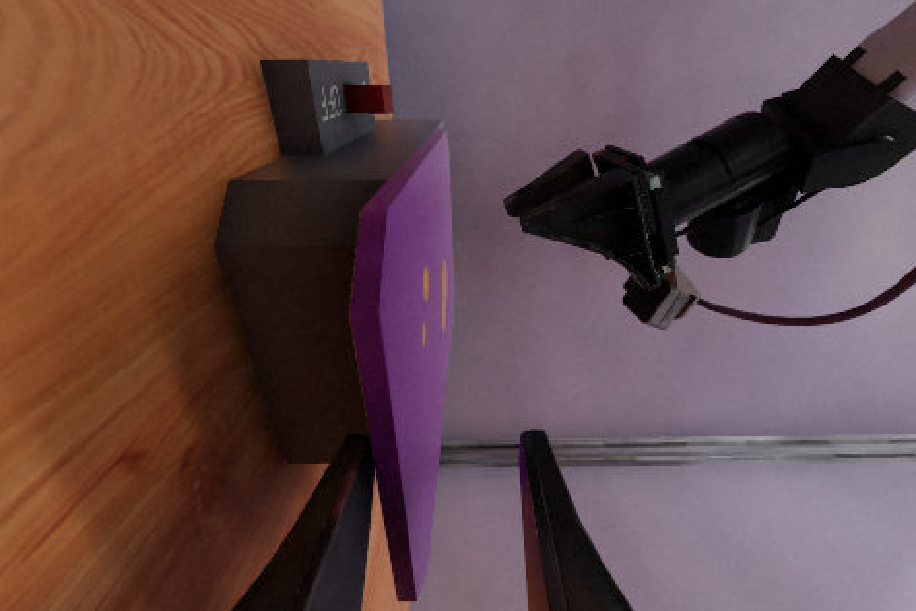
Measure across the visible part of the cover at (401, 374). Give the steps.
Real size ≈ 12.4 cm
Opposite edges: (401, 164), (401, 601)
Size in pixels = 601 − 164 = 437 px
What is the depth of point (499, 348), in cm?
58.9
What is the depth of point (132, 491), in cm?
9.4
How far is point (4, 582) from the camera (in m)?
0.069
